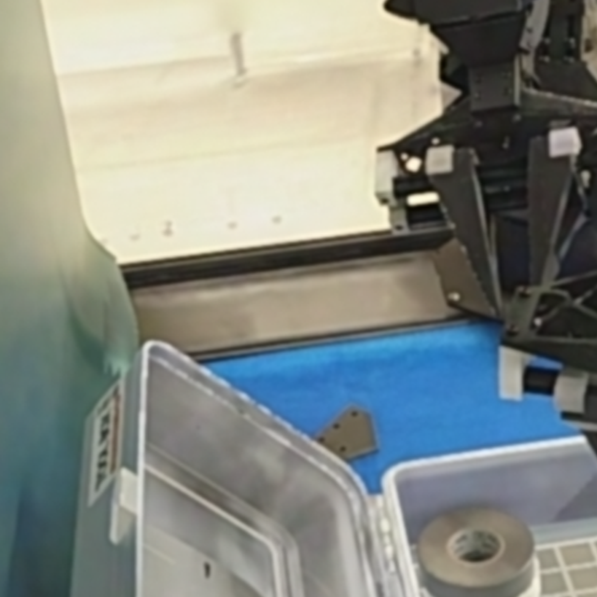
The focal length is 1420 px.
I'm trying to tell which is farther from the camera, the gray tape roll near <499, 527> or pixel <585, 387>.
the gray tape roll near <499, 527>
how far away is pixel <424, 214> from the camera in this shot
(Unit: cm)
82.9 cm
How far from the camera would you say pixel <351, 238> is? (Unit: cm)
131.3 cm
Quick one: pixel <187, 306> or pixel <502, 460>, which is farther out from the camera?
pixel <187, 306>
